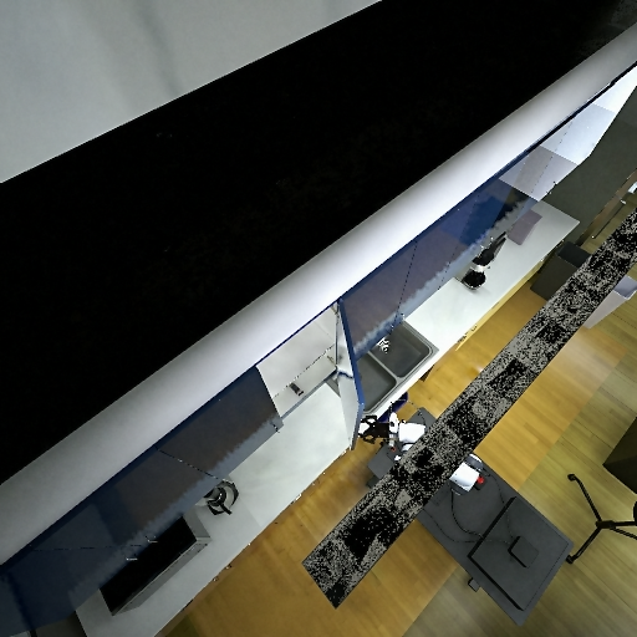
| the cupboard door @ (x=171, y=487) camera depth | 157 cm |
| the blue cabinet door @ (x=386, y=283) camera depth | 176 cm |
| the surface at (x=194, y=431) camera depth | 138 cm |
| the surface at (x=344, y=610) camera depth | 285 cm |
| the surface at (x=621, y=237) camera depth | 121 cm |
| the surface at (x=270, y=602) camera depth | 289 cm |
